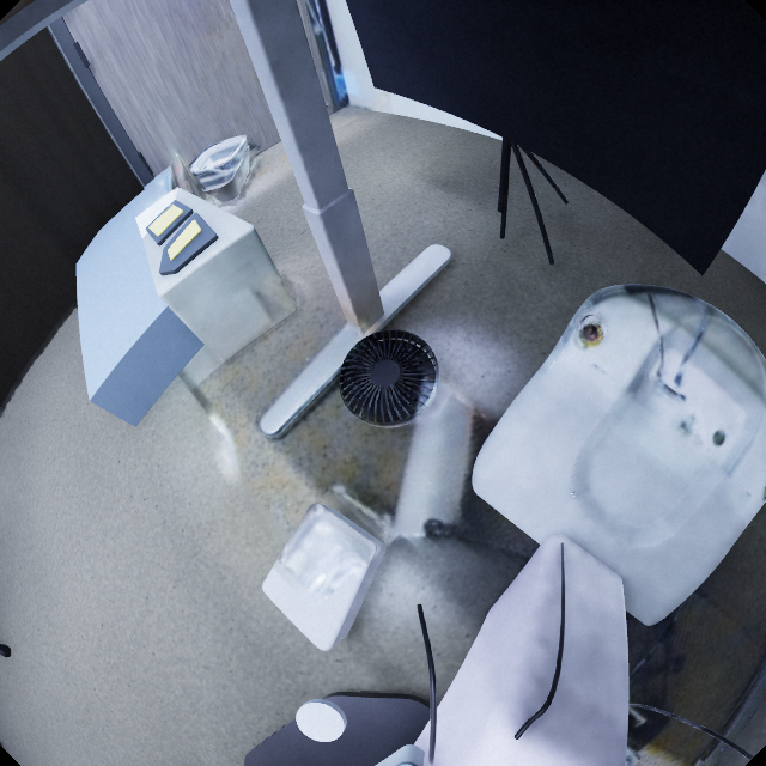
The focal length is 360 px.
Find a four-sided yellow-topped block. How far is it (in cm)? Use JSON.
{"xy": [159, 228], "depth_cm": 73.3}
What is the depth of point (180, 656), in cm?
57.7
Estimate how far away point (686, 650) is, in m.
0.42
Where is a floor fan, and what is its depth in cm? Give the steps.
Position in the image: (387, 380)
Edges: (354, 414), (426, 342)
Size in the image = sqrt((426 - 354)**2 + (414 - 342)**2) = 102 px
Real size ~ 20.5 cm
Distance from the camera = focal length * real size / size in the image = 360 * 20.5 / 102 = 72.4 cm
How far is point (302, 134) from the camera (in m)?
0.41
